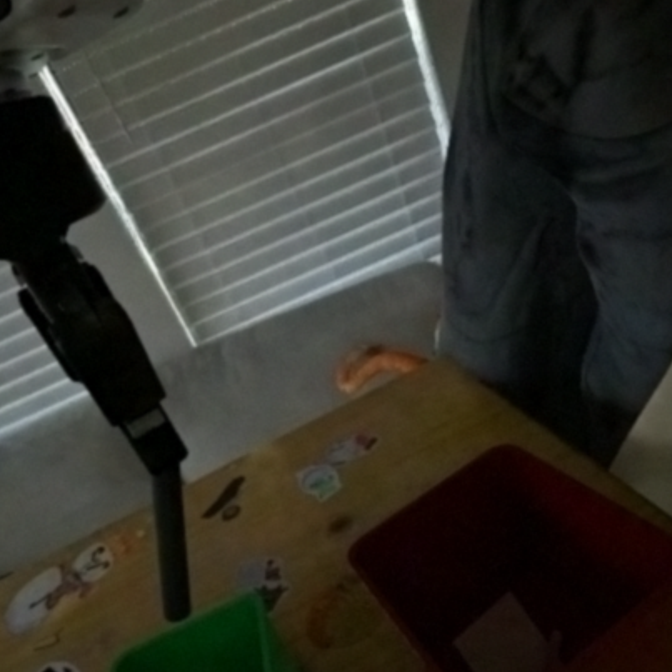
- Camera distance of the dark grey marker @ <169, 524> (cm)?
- 29.8 centimeters from the camera.
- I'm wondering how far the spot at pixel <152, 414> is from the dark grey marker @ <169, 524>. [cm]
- Close to 7.2 centimeters.
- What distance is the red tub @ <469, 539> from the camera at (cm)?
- It's about 36.2 centimeters away.
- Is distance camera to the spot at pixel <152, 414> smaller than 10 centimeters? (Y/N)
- N
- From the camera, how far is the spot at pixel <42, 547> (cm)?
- Roughly 146.8 centimeters from the viewpoint.
